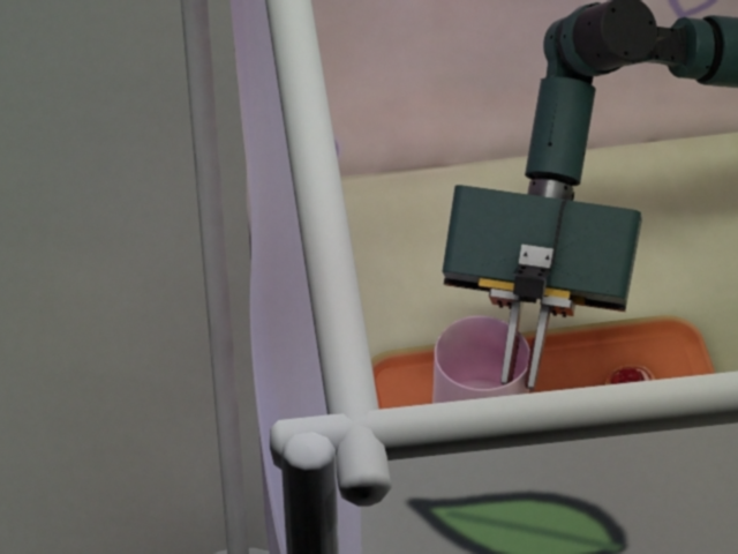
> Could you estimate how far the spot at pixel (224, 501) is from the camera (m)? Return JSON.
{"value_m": 3.02}
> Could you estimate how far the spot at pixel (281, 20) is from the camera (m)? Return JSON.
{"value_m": 1.42}
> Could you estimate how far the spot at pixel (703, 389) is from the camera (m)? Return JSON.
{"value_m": 1.25}
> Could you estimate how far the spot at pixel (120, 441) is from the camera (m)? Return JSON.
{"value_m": 3.33}
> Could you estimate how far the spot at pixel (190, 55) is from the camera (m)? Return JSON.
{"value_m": 2.52}
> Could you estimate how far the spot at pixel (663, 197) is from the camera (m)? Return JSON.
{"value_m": 2.59}
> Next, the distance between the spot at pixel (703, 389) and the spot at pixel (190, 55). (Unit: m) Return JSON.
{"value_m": 1.33}
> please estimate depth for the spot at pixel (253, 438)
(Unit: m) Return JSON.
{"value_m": 3.34}
